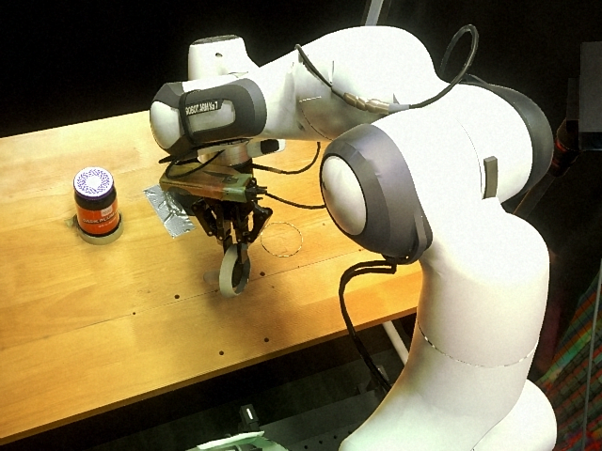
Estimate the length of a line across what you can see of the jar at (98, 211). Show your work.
Real span ≈ 7.0 cm
Edges: (77, 215), (118, 209)
Span in the image = √((118 − 77)² + (215 − 209)²) = 41 px
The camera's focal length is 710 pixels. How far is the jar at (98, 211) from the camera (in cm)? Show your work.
Depth = focal length × real span ÷ span in the image = 710 × 7.0 ÷ 41 = 121.2 cm
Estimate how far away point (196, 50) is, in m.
0.970
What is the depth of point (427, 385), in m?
0.656
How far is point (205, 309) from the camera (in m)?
1.239
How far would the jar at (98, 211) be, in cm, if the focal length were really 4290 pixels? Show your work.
Depth = focal length × real span ÷ span in the image = 4290 × 7.0 ÷ 41 = 732.4 cm
